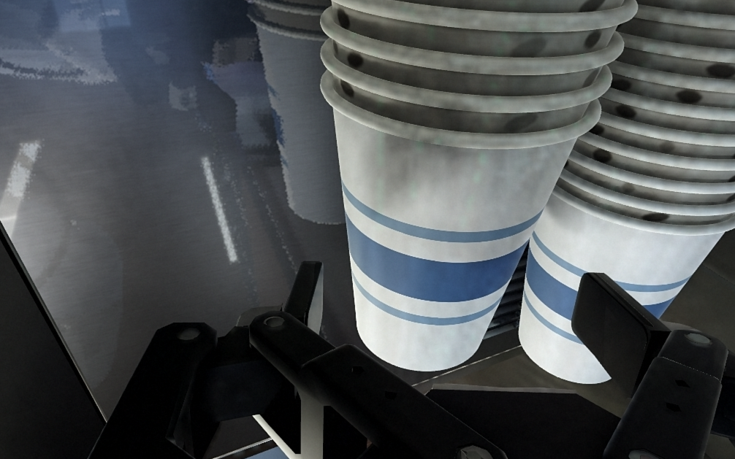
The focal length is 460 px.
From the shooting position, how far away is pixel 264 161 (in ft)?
0.68

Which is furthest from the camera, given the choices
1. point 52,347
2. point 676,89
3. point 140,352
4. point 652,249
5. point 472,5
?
point 140,352

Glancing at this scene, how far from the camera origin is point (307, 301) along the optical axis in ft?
0.41

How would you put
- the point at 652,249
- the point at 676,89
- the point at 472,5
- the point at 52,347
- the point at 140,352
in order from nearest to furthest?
the point at 472,5
the point at 676,89
the point at 652,249
the point at 52,347
the point at 140,352

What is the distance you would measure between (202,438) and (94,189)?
123mm

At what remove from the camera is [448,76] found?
0.374 ft

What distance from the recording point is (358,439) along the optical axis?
0.323ft

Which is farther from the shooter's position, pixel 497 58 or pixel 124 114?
pixel 124 114

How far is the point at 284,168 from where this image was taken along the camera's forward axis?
0.21 m

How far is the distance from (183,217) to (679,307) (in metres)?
0.52

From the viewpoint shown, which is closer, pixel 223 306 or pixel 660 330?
pixel 660 330

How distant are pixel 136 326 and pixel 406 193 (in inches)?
6.48

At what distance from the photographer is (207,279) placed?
0.754 feet

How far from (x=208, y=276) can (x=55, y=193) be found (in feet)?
0.25

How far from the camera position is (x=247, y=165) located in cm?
20.4

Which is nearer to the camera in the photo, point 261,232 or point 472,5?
point 472,5

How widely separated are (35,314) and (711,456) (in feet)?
2.07

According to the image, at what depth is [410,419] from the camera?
2.99 inches

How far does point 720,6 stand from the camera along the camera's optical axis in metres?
0.14

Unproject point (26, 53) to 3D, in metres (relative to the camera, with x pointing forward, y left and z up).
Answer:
(0.151, 0.111, 0.057)

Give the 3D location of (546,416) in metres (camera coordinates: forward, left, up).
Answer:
(0.089, -0.034, -0.036)

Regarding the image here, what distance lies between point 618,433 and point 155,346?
8.9cm

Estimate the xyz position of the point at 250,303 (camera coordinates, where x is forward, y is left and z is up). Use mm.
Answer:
(250, 63, -40)
